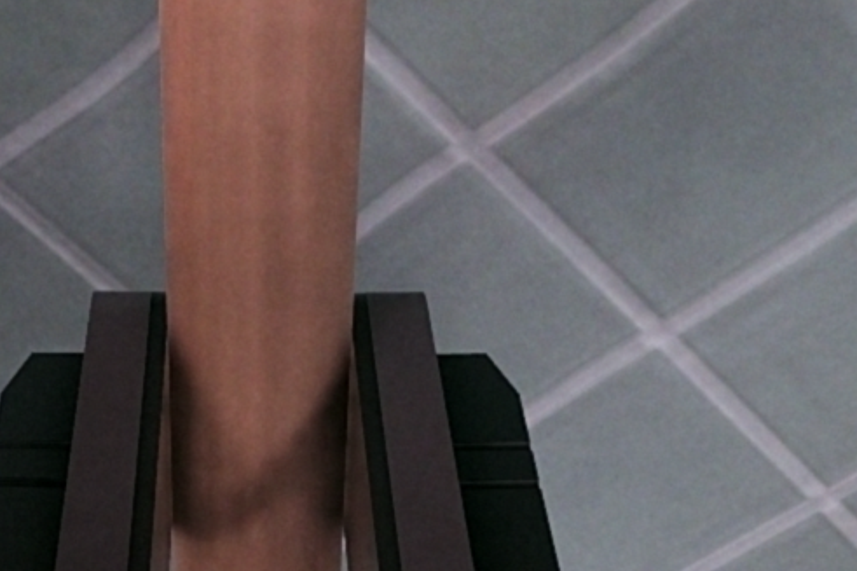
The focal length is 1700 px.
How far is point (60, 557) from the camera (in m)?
0.119
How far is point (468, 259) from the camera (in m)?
0.219
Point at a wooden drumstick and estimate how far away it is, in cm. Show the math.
Location: (243, 421)
Endpoints: (158, 34), (364, 34)
Size in the image = 364 - 158 = 206 px
Real size ≈ 1.5 cm
Distance from the camera = focal length × real size / size in the image = 1700 × 1.5 / 206 = 12.4 cm
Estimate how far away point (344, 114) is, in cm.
12.5
